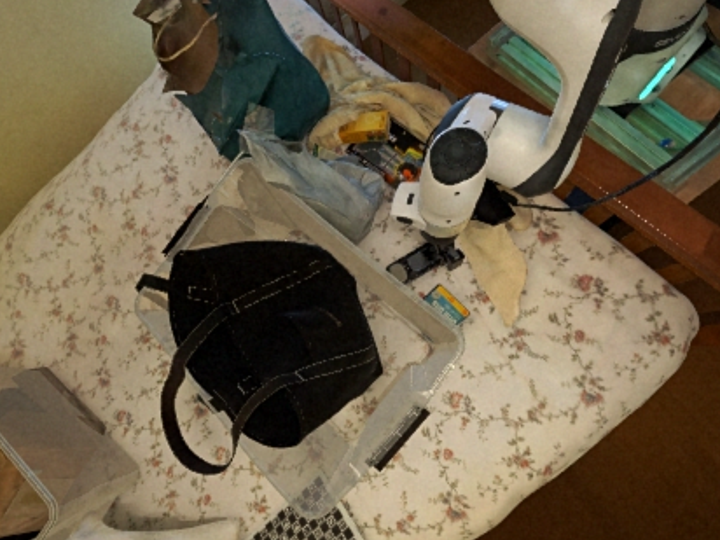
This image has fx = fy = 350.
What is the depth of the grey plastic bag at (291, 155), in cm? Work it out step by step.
True size: about 30.9 cm
Endpoints: (244, 121), (375, 215)
Size in pixels = sqrt((375 - 244)^2 + (215 - 121)^2) = 161 px
Depth = focal length * true size / size in pixels = 350 * 30.9 / 161 = 67.2 cm
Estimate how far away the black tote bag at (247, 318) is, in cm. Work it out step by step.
True size: about 37.7 cm
Endpoints: (224, 244), (288, 447)
Size in pixels = sqrt((288 - 224)^2 + (447 - 244)^2) = 213 px
Depth = focal length * true size / size in pixels = 350 * 37.7 / 213 = 61.9 cm
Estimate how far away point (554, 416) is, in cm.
67.7
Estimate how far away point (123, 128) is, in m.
1.050
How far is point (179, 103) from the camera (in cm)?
101.7
